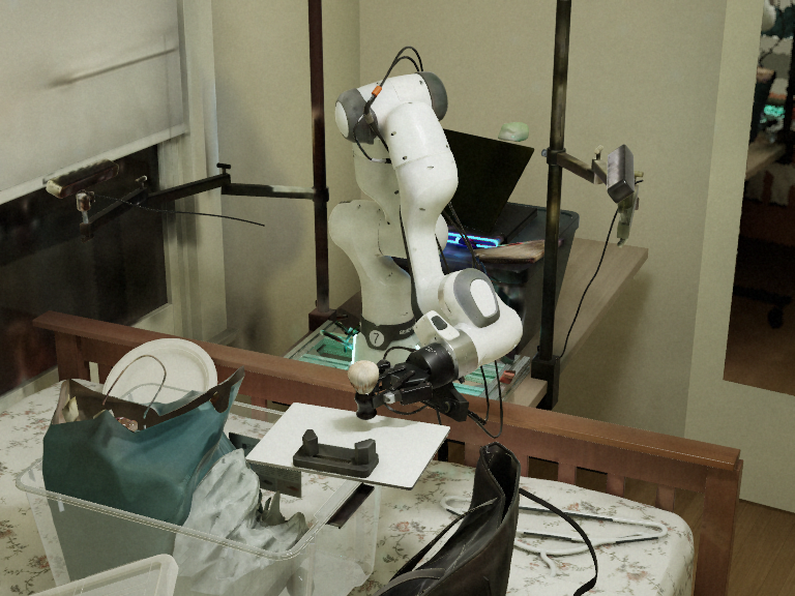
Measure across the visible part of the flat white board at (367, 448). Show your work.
Physical size ~ 30.1 cm
Opposite edges: (267, 433), (432, 459)
Apparent size = sqrt((432 - 267)**2 + (459 - 433)**2) = 167 px
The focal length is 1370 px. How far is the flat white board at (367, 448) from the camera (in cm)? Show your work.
Distance from the camera = focal length * physical size / apparent size = 1370 * 30.1 / 167 = 246.9 cm
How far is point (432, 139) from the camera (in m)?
2.465
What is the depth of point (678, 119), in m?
3.844
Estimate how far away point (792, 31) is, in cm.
357.0
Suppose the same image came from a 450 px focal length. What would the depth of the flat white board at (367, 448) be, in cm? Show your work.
Distance from the camera = focal length * physical size / apparent size = 450 * 30.1 / 167 = 81.1 cm
